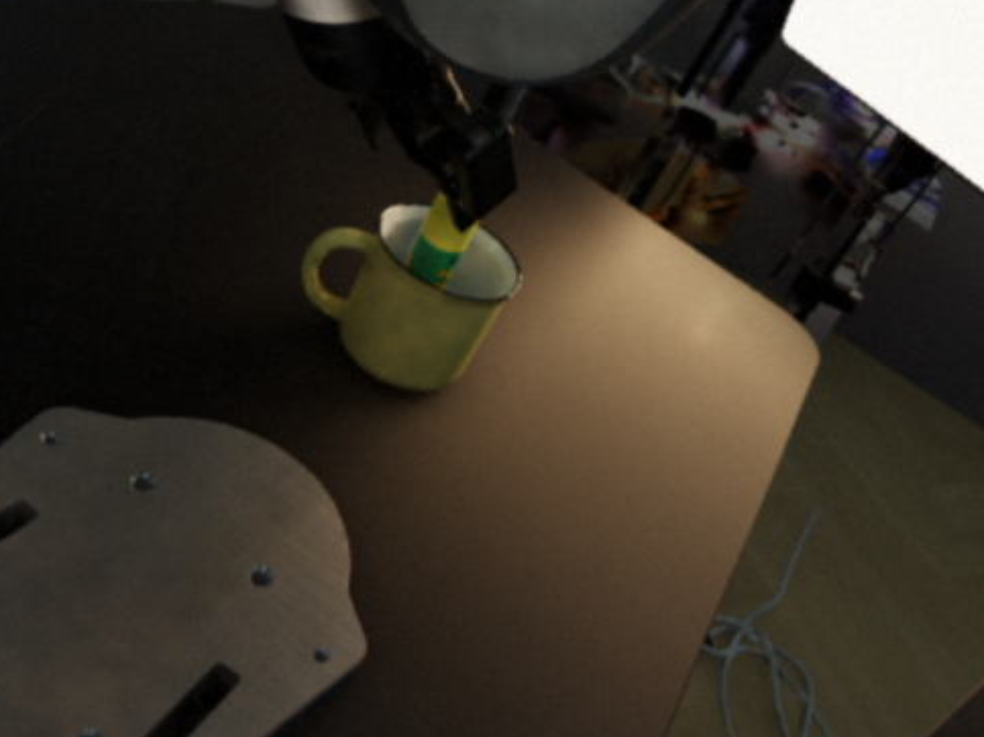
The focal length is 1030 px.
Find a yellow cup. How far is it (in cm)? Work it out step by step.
Pixel: (426, 338)
Edges: (325, 232), (482, 338)
Apparent span = √((482 - 325)² + (338 - 232)²) = 189 px
True span ≈ 11.5 cm
Depth = focal length · true span / apparent span = 1030 · 11.5 / 189 = 62.7 cm
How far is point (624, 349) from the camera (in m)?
0.810
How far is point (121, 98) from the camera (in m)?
0.763
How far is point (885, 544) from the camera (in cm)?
213.2
